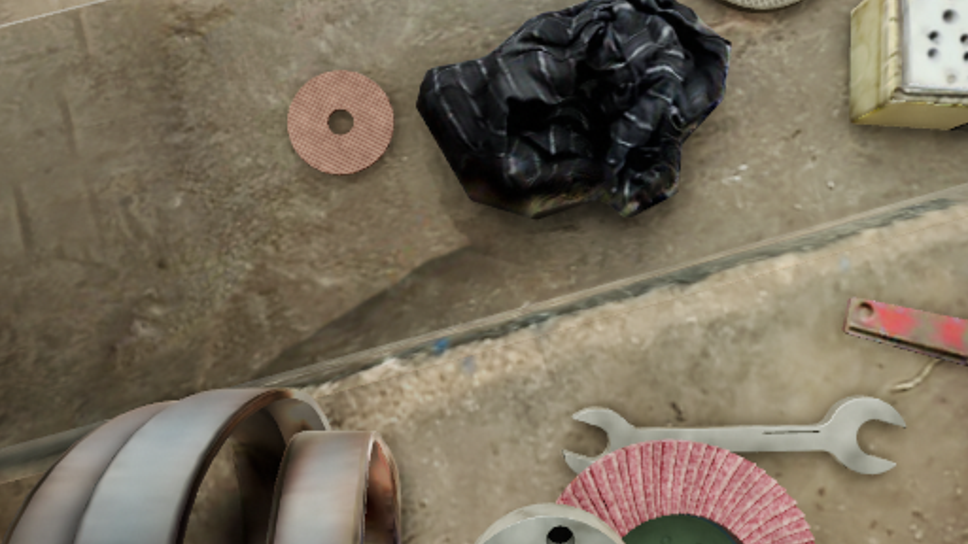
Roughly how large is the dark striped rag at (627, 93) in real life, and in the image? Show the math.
Physical size: about 16.1 cm
Opposite edges: (459, 179), (730, 41)
Apparent size = sqrt((730 - 459)^2 + (179 - 41)^2) = 304 px
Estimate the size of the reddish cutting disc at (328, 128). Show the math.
Physical size: about 6.4 cm
Opposite edges: (293, 146), (389, 98)
Apparent size = sqrt((389 - 293)^2 + (146 - 98)^2) = 107 px
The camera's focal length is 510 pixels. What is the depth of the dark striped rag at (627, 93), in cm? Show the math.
Depth = focal length * physical size / apparent size = 510 * 16.1 / 304 = 27.0 cm
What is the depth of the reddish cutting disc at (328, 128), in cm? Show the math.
Depth = focal length * physical size / apparent size = 510 * 6.4 / 107 = 30.5 cm
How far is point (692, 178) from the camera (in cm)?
30.9
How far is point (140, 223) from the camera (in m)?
0.30
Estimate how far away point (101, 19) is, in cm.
31.0
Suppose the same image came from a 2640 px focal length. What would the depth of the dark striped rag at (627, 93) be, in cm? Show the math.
Depth = focal length * physical size / apparent size = 2640 * 16.1 / 304 = 139.8 cm
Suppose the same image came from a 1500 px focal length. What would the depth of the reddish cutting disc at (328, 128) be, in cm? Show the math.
Depth = focal length * physical size / apparent size = 1500 * 6.4 / 107 = 89.7 cm
